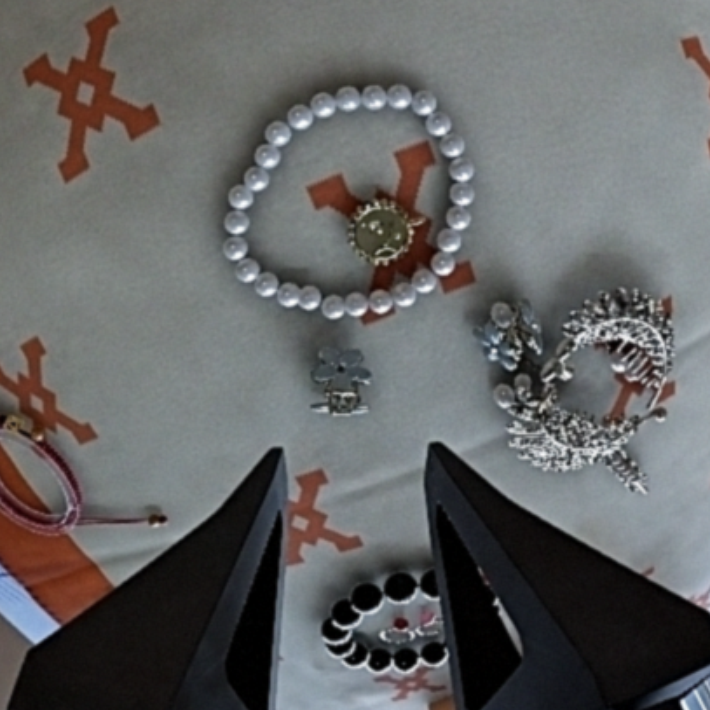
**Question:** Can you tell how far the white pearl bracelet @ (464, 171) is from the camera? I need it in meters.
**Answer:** Roughly 0.121m from the viewpoint.

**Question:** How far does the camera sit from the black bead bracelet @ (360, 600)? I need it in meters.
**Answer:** Maybe 0.183m.

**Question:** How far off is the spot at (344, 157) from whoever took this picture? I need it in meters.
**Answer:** Roughly 0.125m from the viewpoint.

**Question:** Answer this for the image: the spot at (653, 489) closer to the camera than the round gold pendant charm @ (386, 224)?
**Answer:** No.

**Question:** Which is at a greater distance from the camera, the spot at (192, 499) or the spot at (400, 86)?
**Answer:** That's the spot at (192, 499).

